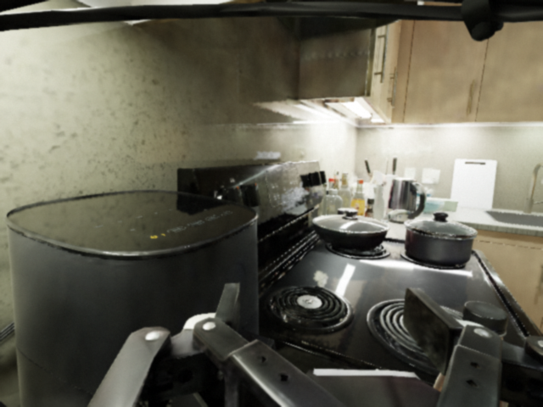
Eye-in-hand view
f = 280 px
Operator: What's the distance to the spot at x=282, y=330 from the camera position?
Robot: Roughly 20.9 inches.
Operator: Who is nearer to the camera, the spot at x=70, y=271 or the spot at x=267, y=124?
Robot: The spot at x=70, y=271.
Operator: What's the z-distance of the dark pot at x=455, y=253 from the camera?
Robot: Roughly 31.9 inches.
